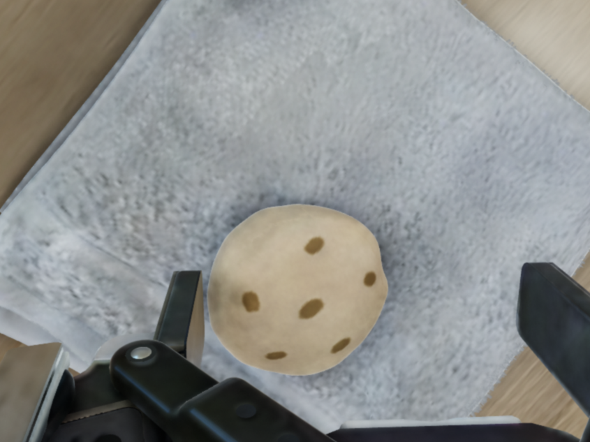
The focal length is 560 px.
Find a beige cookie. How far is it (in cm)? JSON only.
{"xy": [286, 274], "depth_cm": 15.1}
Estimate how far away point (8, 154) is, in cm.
19.5
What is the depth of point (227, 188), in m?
0.175
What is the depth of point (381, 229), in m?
0.184
